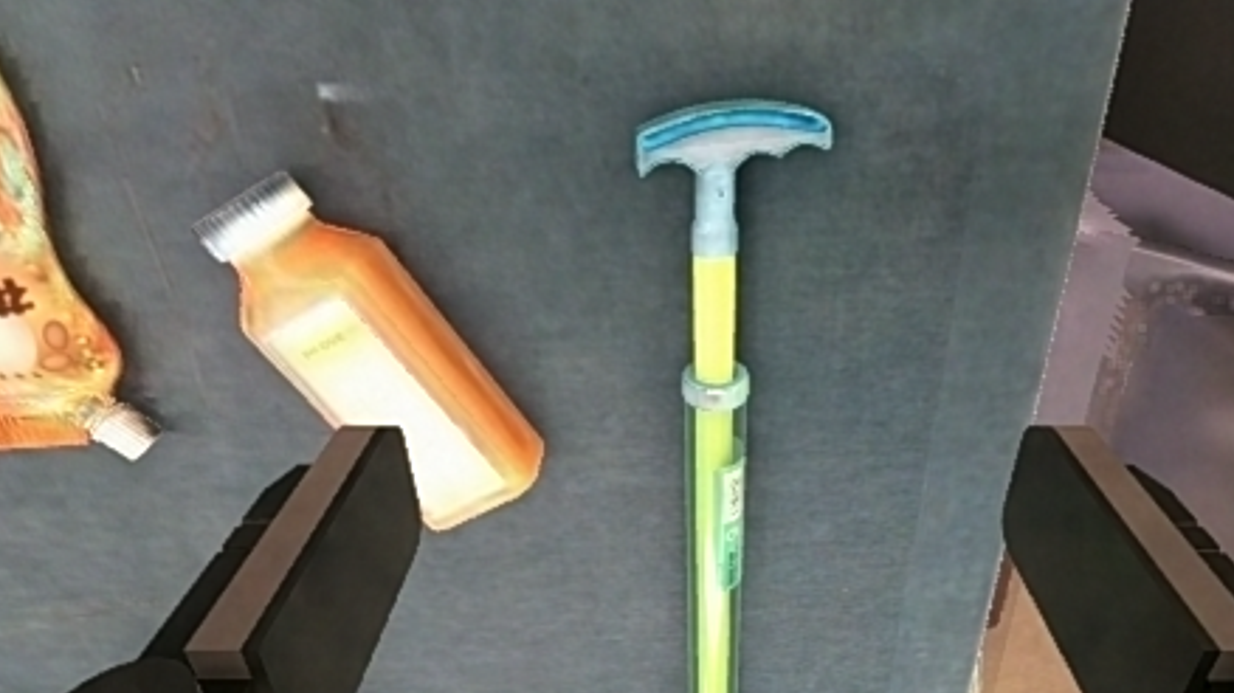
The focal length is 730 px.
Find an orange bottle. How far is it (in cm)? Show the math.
Location: (300, 316)
Edge pixels: (266, 236), (509, 500)
Size in pixels = sqrt((509 - 266)**2 + (500 - 236)**2) = 359 px
True size ~ 14.6 cm
Depth = focal length * true size / size in pixels = 730 * 14.6 / 359 = 29.7 cm
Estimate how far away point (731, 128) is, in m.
0.274
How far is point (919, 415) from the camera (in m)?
0.356
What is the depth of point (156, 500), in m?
0.380
